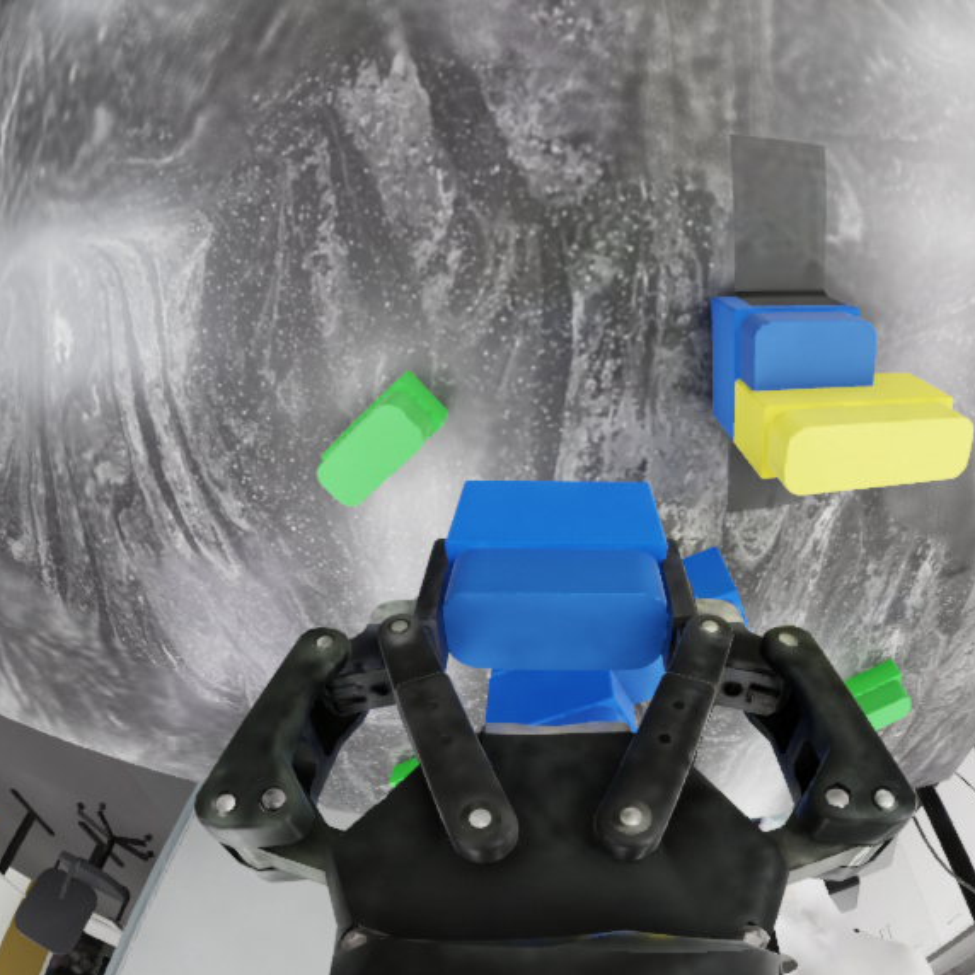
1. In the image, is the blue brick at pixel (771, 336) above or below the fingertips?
Above.
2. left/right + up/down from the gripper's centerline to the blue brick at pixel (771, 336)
Right 3.4 inches and up 2.3 inches.
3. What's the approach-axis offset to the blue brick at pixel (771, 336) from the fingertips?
Approx. 2.7 inches.
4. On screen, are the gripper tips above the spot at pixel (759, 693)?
Yes.
